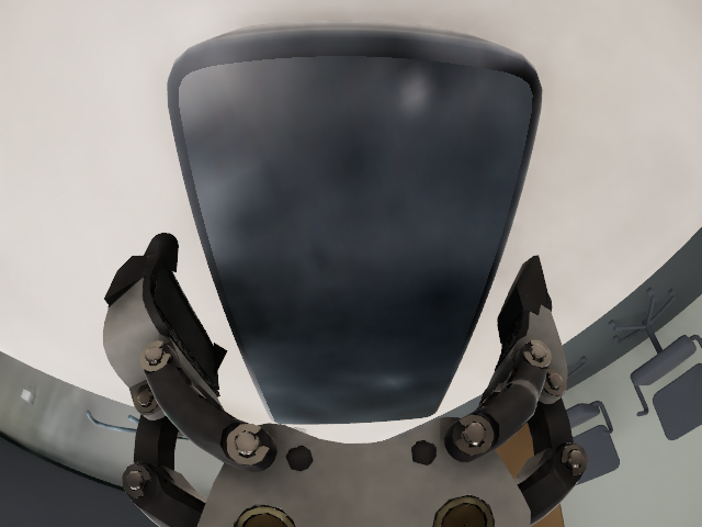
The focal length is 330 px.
farther from lens, the surface at [438, 157] or the surface at [449, 283] = surface at [449, 283]
the surface at [460, 293] range from camera (millimeters) = 102
nearer to lens (the surface at [251, 328] / the surface at [341, 139]) = surface at [341, 139]
true distance the surface at [438, 157] to the surface at [507, 214] (millimeters) = 27
